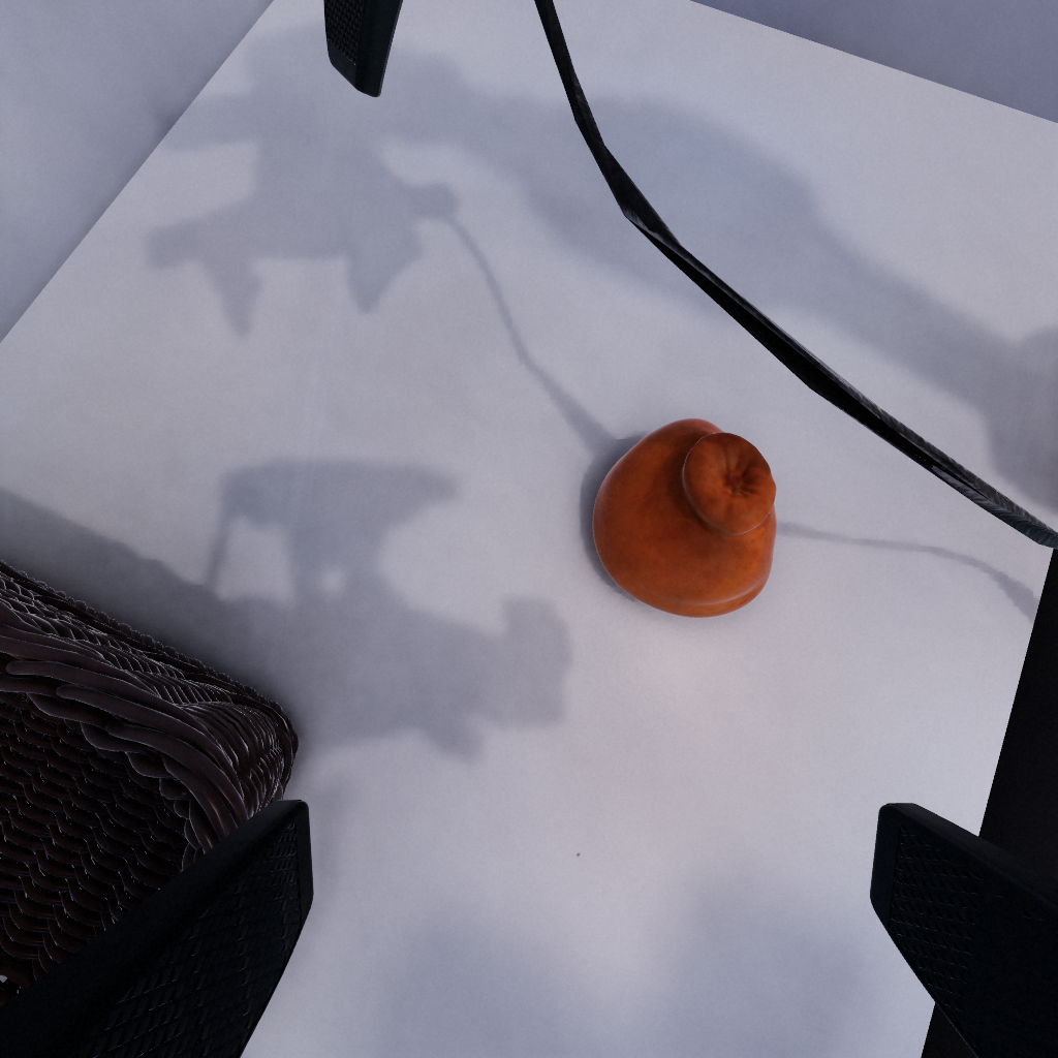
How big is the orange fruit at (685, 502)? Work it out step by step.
Actual size ≈ 8.9 cm
Edges: (685, 418), (685, 616)
Apparent size = 616 − 418 = 198 px
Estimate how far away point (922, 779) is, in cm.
18.0
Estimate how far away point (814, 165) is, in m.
0.241
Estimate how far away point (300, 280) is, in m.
0.231
